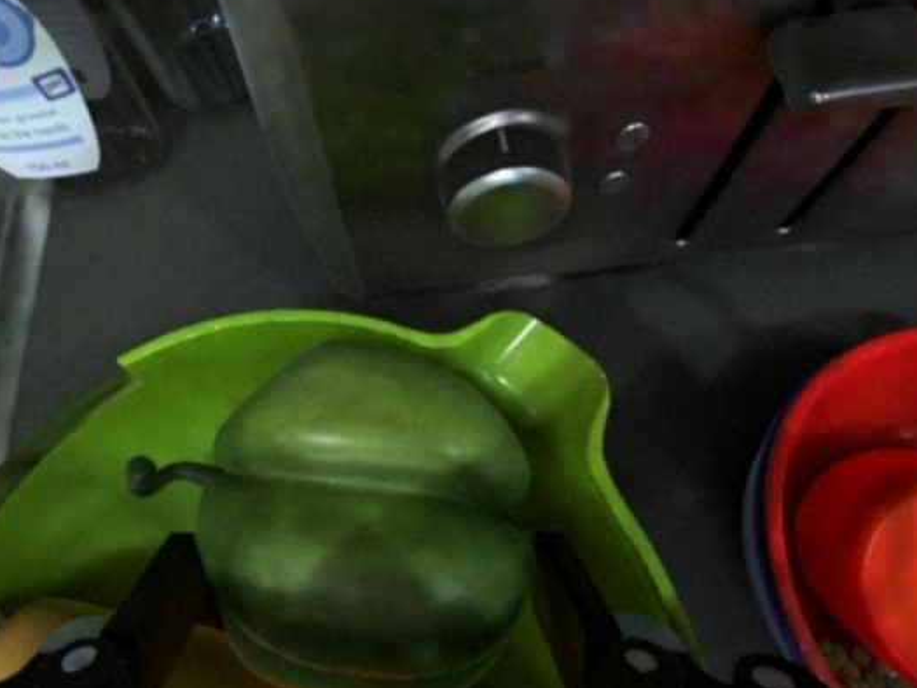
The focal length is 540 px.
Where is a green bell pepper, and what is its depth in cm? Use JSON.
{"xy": [385, 456], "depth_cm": 11.8}
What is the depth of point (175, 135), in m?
0.299
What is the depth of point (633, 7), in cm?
11.1
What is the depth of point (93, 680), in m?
0.090
